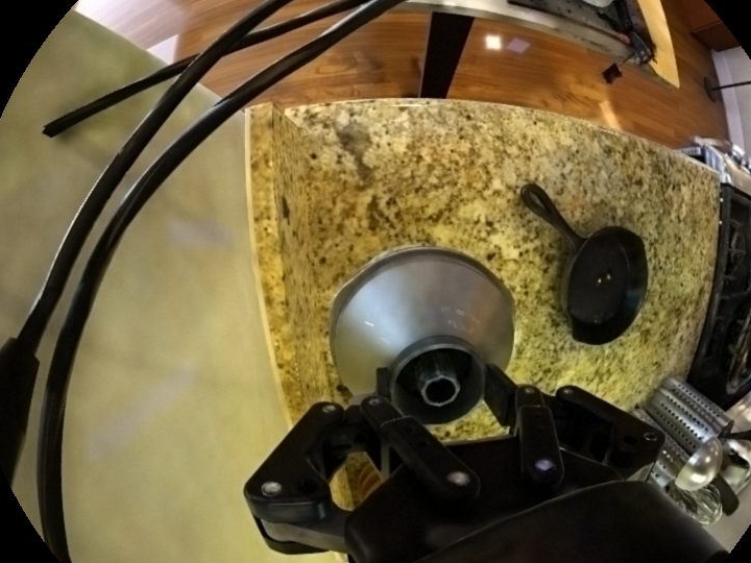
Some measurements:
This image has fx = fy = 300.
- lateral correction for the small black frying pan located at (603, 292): right by 270 millimetres
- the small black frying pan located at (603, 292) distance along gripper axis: 160 millimetres
